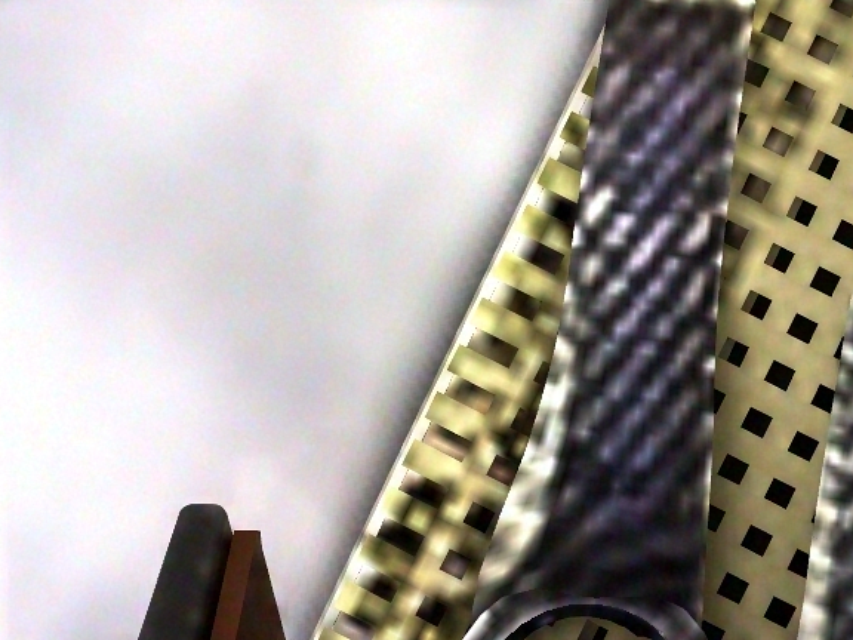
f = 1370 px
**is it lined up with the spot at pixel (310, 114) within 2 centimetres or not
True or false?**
false

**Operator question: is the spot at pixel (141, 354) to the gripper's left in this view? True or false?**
true

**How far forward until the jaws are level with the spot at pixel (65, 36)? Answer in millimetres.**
97 millimetres

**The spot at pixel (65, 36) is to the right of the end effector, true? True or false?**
false

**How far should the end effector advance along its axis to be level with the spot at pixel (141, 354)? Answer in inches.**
2.6 inches

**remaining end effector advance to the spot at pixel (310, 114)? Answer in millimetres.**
89 millimetres

